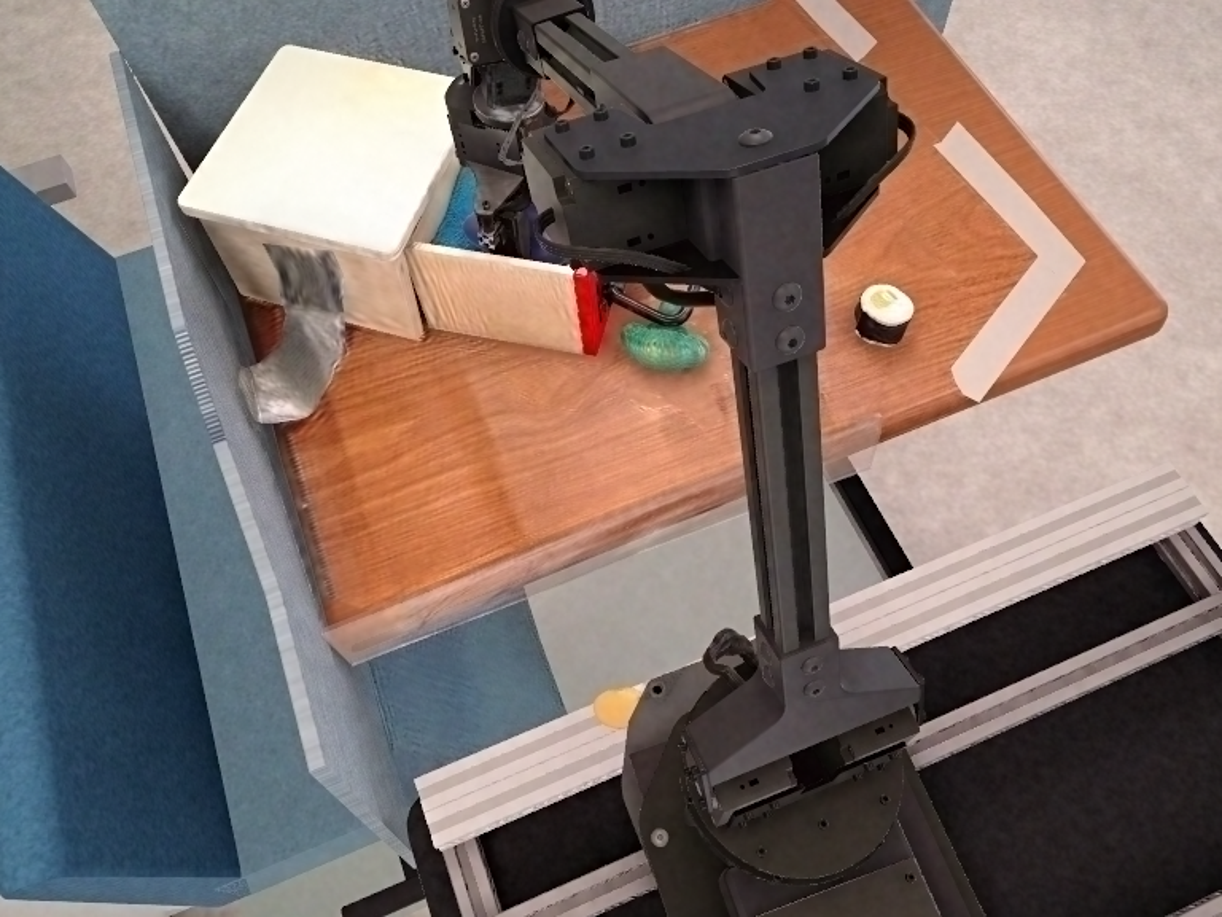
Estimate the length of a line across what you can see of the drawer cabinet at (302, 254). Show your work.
True span ≈ 25.2 cm
Opposite edges: (271, 423), (339, 54)
Span in pixels = √((339 - 271)² + (423 - 54)²) = 375 px
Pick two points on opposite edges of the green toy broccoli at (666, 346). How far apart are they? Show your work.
True span ≈ 5.6 cm
Opposite edges: (623, 344), (709, 348)
Span in pixels = √((709 - 623)² + (348 - 344)²) = 86 px
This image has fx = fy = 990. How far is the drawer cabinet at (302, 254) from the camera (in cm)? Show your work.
Depth = focal length · true span / span in pixels = 990 · 25.2 / 375 = 66.5 cm
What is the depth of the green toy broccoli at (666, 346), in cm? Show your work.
Depth = focal length · true span / span in pixels = 990 · 5.6 / 86 = 64.5 cm
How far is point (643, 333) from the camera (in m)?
0.645
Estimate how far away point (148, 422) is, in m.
0.888
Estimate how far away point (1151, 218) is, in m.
1.523
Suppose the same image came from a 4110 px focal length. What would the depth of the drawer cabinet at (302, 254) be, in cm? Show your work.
Depth = focal length · true span / span in pixels = 4110 · 25.2 / 375 = 276.2 cm
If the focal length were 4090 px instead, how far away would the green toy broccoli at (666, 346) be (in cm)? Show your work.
Depth = focal length · true span / span in pixels = 4090 · 5.6 / 86 = 266.3 cm
